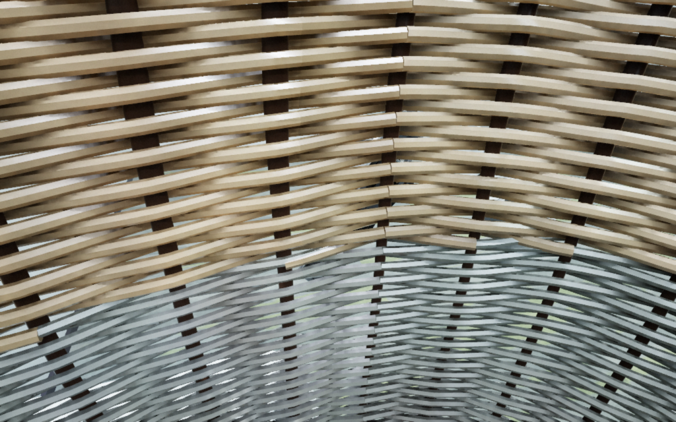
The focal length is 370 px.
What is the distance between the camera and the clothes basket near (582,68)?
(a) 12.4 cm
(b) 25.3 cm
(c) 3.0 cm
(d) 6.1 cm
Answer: a
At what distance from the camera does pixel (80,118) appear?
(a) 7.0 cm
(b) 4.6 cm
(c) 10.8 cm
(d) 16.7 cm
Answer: c
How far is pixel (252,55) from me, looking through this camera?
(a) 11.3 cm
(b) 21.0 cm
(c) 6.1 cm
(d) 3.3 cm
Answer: a
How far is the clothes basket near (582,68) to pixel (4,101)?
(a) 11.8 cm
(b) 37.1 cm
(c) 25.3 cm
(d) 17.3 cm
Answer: d
